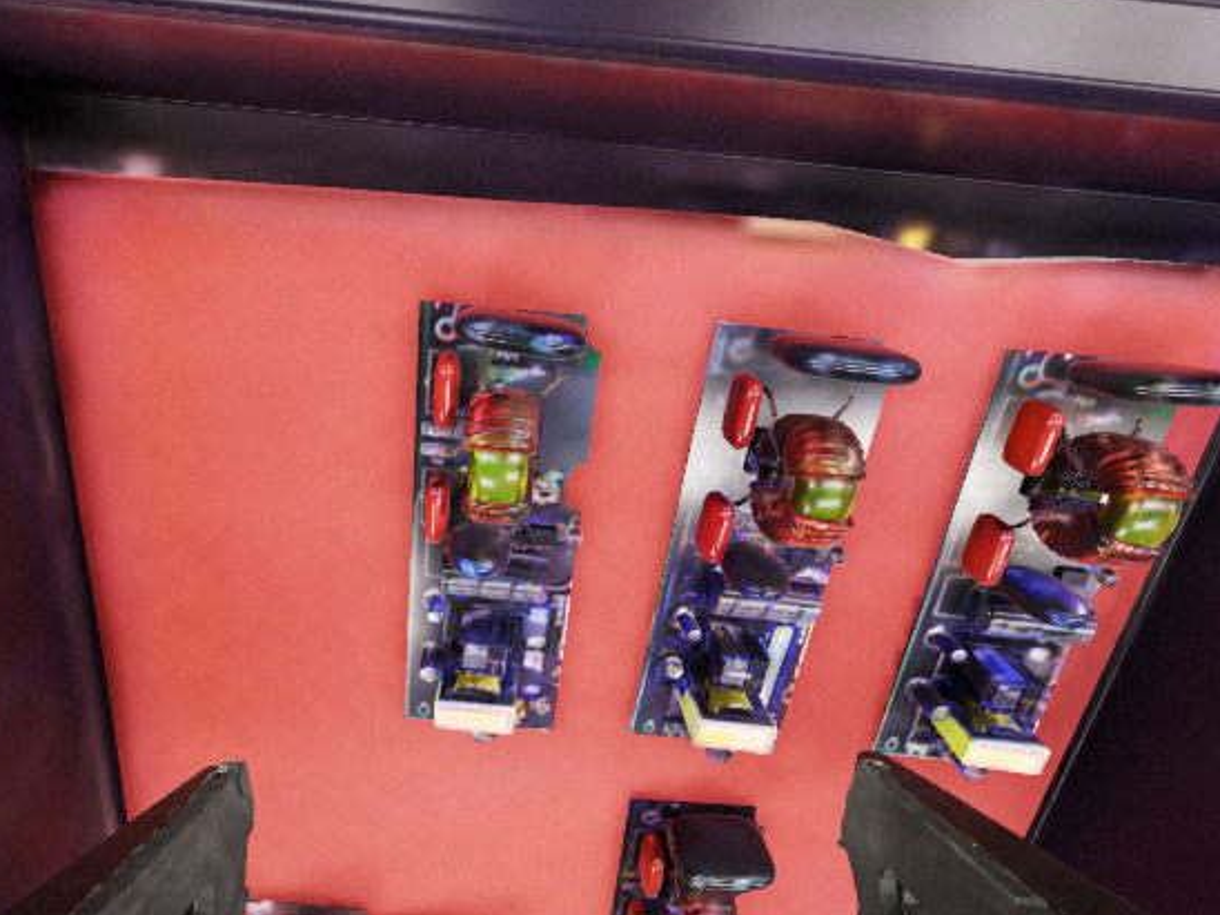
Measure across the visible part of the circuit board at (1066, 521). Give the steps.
True size ≈ 15.6 cm
Endpoints: (979, 778), (1122, 358)
Size in pixels = √((1122 − 979)² + (778 − 358)²) = 444 px
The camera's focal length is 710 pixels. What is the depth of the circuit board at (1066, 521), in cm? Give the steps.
Distance = focal length × true size / size in pixels = 710 × 15.6 / 444 = 24.9 cm
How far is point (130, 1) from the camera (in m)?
0.14
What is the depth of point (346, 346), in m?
0.24
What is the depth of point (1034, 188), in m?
0.24
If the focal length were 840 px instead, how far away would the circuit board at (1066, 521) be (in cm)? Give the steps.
Distance = focal length × true size / size in pixels = 840 × 15.6 / 444 = 29.5 cm
